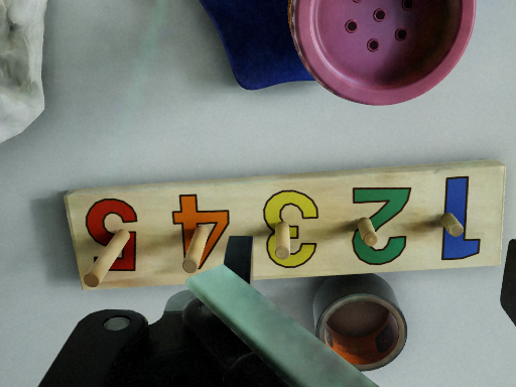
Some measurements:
Question: Side of the wooden number peg board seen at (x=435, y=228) with respect to the end effector: left or right?
Answer: Right.

Question: how far ahead along the gripper direction is the tape roll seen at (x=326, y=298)
Answer: About 10.2 centimetres.

Question: the 3d offset from hand to pixel (x=93, y=110) in hand frame
Answer: Left: 11.9 centimetres, then up: 1.9 centimetres, then forward: 12.3 centimetres.

Question: Teleop check — nudging the hand 5.2 centimetres forward, would it still be short of the wooden number peg board? Write 1 for yes and 0 for no.
Answer: 1

